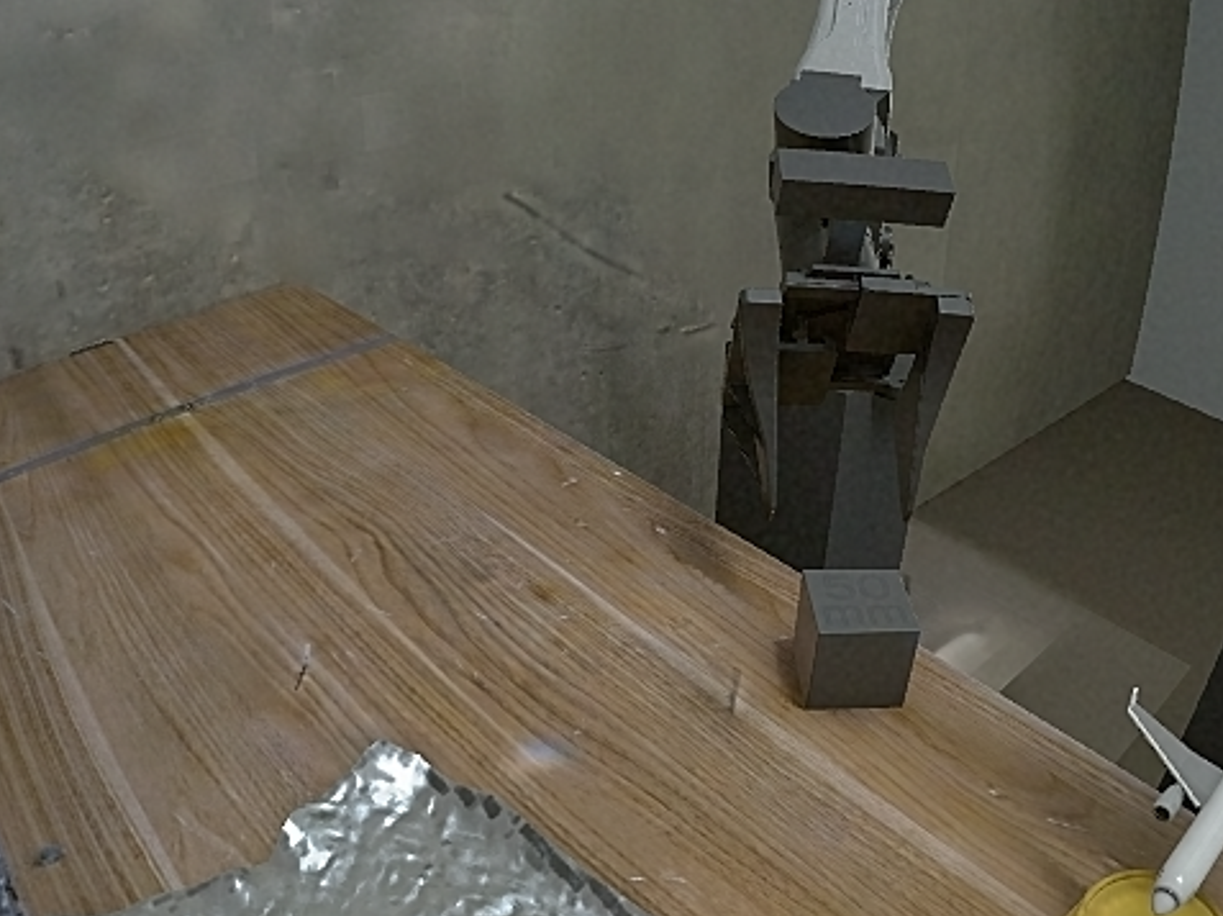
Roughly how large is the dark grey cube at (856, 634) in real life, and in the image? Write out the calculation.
Actual size ~ 7.1 cm
Edge pixels: (856, 570), (856, 708)
Apparent size = 708 - 570 = 138 px
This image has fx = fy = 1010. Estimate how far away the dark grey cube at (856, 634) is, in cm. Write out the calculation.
Depth = focal length * actual size / apparent size = 1010 * 7.1 / 138 = 52.0 cm
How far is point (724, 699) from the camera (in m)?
0.516
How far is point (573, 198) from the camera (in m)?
1.252
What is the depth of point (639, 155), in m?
1.293
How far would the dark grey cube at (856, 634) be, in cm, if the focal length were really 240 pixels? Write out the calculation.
Depth = focal length * actual size / apparent size = 240 * 7.1 / 138 = 12.3 cm
